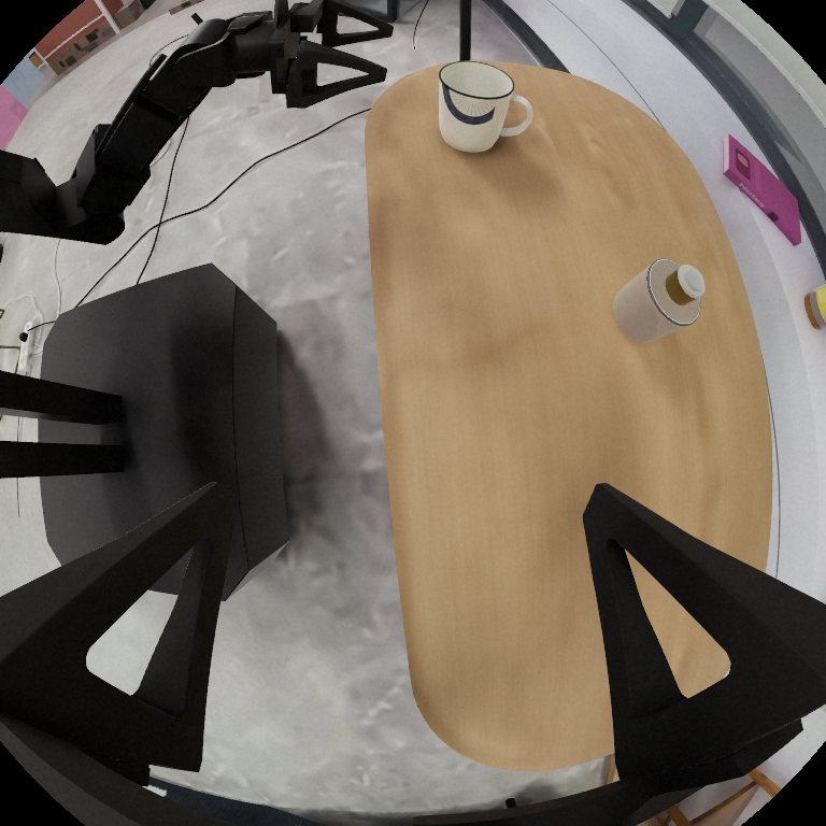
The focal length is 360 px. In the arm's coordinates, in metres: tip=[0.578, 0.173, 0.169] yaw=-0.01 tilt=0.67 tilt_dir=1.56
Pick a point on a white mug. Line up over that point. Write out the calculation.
White mug: pixel (478, 111)
Spot straight below the gripper: (411, 462)
Offset right in the picture ≈ 0.067 m
Offset up in the picture ≈ 0.351 m
Picture right, in the arm's axes = (cos(yaw), sin(yaw)) = (cos(-0.01), sin(-0.01)) = (1.000, -0.010)
Picture up, in the arm's axes = (-sin(yaw), cos(yaw)) = (0.010, 1.000)
Move = offset right × picture right + offset up × picture up = 0.067 × (1.000, -0.010) + 0.351 × (0.010, 1.000) = (0.071, 0.350) m
New position = tip + move = (0.578, 0.173) + (0.071, 0.350) = (0.649, 0.523) m
Length of the move = √(0.071² + 0.350²) = 0.357 m
Lined up already (within 0.02 m)? 0.357 ≥ 0.02, so no
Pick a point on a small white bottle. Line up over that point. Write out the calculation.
Small white bottle: pixel (649, 298)
Spot straight below the gripper: (411, 462)
Offset right in the picture ≈ 0.215 m
Offset up in the picture ≈ 0.143 m
Picture right, in the arm's axes = (cos(yaw), sin(yaw)) = (cos(-0.01), sin(-0.01)) = (1.000, -0.010)
Picture up, in the arm's axes = (-sin(yaw), cos(yaw)) = (0.010, 1.000)
Move = offset right × picture right + offset up × picture up = 0.215 × (1.000, -0.010) + 0.143 × (0.010, 1.000) = (0.216, 0.141) m
New position = tip + move = (0.578, 0.173) + (0.216, 0.141) = (0.794, 0.314) m
Length of the move = √(0.216² + 0.141²) = 0.258 m
Lined up already (within 0.02 m)? 0.258 ≥ 0.02, so no
